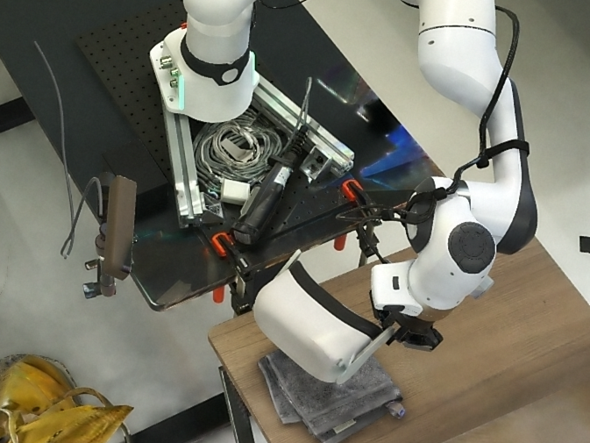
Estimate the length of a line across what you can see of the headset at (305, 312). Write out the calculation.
Real size: about 19.2 cm
Edge pixels: (269, 282), (364, 361)
Size in the image = sqrt((364 - 269)^2 + (361 - 282)^2) = 124 px
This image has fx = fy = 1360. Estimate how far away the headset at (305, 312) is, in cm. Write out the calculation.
Distance = focal length * real size / size in the image = 1360 * 19.2 / 124 = 210.6 cm
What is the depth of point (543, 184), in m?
3.408
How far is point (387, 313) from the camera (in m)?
2.114
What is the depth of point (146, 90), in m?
2.585
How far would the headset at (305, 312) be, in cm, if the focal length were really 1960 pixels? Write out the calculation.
Distance = focal length * real size / size in the image = 1960 * 19.2 / 124 = 303.5 cm
